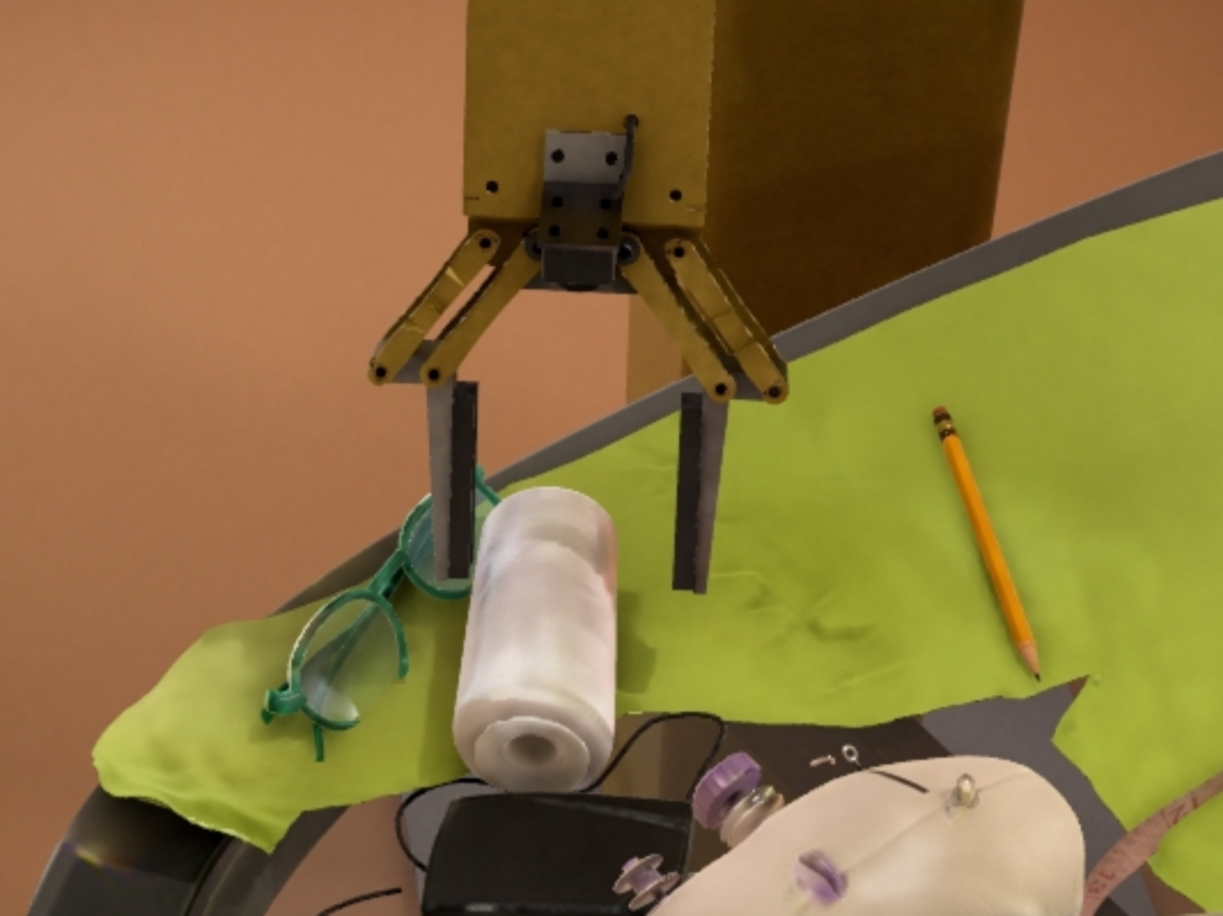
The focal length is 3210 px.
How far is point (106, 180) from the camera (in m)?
2.485
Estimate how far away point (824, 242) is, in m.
1.606
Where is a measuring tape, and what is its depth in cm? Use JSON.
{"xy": [1123, 862], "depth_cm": 111.5}
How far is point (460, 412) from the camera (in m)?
1.117
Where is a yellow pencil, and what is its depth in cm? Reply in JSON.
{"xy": [953, 446], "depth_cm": 125.4}
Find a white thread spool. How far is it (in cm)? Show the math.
Position in the image: (567, 600)
Edge pixels: (465, 638), (614, 640)
Span in the image = sqrt((614 - 465)^2 + (640 - 638)^2) = 149 px
Real span ≈ 5.3 cm
Depth = focal length * real span / span in the image = 3210 * 5.3 / 149 = 114.2 cm
